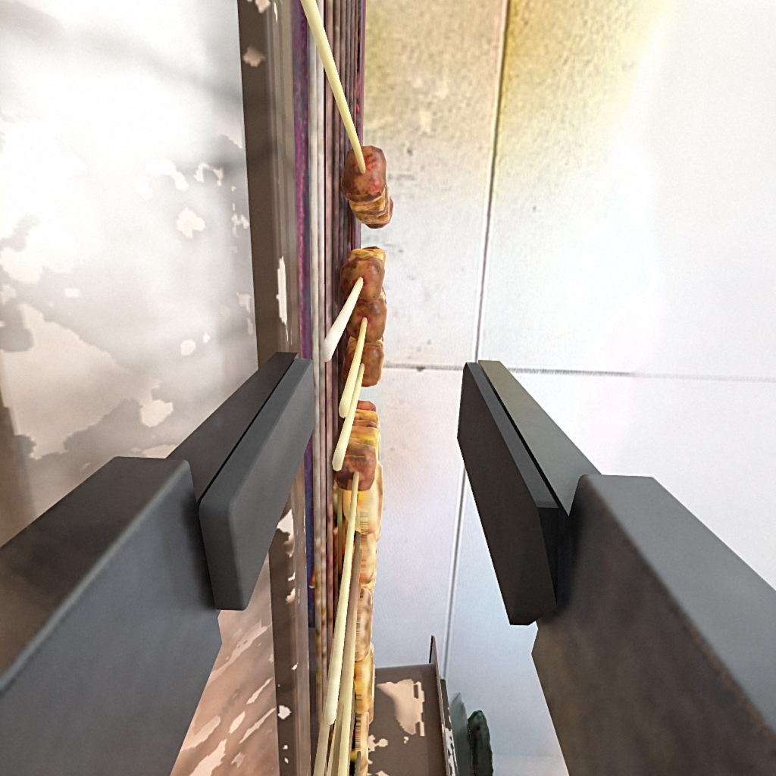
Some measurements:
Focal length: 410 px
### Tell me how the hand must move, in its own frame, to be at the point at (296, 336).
Left 1.5 inches / down 0.5 inches / forward 3.4 inches.

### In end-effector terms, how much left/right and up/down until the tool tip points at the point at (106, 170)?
Left 2.8 inches / up 1.7 inches.

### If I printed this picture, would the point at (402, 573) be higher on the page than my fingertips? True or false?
False.

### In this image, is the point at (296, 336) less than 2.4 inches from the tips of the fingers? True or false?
False.

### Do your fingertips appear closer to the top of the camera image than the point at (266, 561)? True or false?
True.

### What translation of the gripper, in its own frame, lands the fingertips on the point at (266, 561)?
Left 2.0 inches / down 3.9 inches / forward 2.1 inches.

